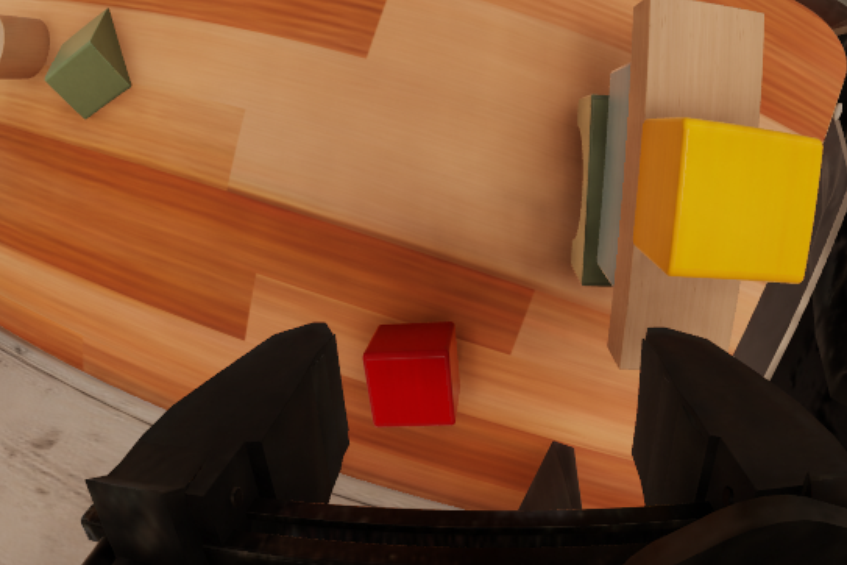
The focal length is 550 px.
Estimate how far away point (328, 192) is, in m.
0.19
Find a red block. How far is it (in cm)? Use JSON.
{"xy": [421, 362], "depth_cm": 18.1}
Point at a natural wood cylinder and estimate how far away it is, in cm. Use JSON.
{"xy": [22, 42], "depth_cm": 14.6}
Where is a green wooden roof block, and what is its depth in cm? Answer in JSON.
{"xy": [95, 80], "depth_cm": 16.3}
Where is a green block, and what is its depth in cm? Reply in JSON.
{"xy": [593, 130], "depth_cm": 15.7}
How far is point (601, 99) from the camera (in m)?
0.15
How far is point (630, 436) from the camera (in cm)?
22.6
